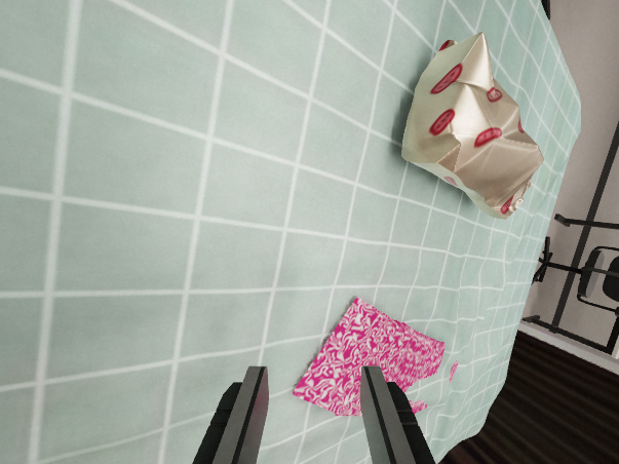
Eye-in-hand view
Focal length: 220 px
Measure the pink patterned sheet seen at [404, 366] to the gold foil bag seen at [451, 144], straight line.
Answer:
0.213 meters
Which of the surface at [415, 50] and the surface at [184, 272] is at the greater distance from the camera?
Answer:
the surface at [415, 50]
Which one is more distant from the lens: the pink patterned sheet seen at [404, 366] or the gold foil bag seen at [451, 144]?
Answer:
the pink patterned sheet
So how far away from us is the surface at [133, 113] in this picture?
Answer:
0.092 meters
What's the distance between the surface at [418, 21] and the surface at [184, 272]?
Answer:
0.226 meters
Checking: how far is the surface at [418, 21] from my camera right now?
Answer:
0.152 meters
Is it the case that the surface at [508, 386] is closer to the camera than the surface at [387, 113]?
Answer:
nope
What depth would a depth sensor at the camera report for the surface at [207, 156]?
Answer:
0.108 meters
